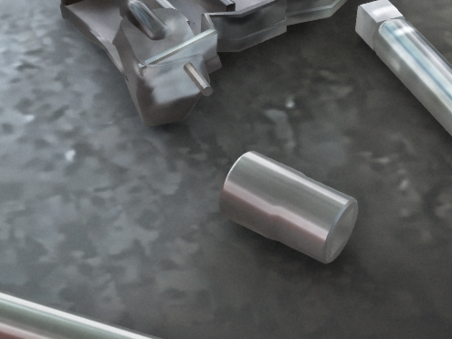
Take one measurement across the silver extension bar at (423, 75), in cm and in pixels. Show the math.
Actual span ≈ 1.6 cm
Edge pixels: (409, 90), (444, 57)
Span in pixels = √((444 − 409)² + (90 − 57)²) = 48 px
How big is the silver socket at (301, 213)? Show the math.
Actual span ≈ 4.3 cm
Edge pixels: (226, 177), (349, 236)
Span in pixels = √((349 − 226)² + (236 − 177)²) = 136 px
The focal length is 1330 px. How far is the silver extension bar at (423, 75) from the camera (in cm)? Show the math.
Depth = focal length × actual span / span in pixels = 1330 × 1.6 / 48 = 44.3 cm
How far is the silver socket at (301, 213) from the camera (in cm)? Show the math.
Depth = focal length × actual span / span in pixels = 1330 × 4.3 / 136 = 42.1 cm
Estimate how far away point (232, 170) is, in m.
0.41
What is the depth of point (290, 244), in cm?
40.9
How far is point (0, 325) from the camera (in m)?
0.38
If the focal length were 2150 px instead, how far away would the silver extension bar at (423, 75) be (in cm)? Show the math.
Depth = focal length × actual span / span in pixels = 2150 × 1.6 / 48 = 71.7 cm
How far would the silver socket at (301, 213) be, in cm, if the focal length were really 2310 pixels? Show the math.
Depth = focal length × actual span / span in pixels = 2310 × 4.3 / 136 = 73.0 cm
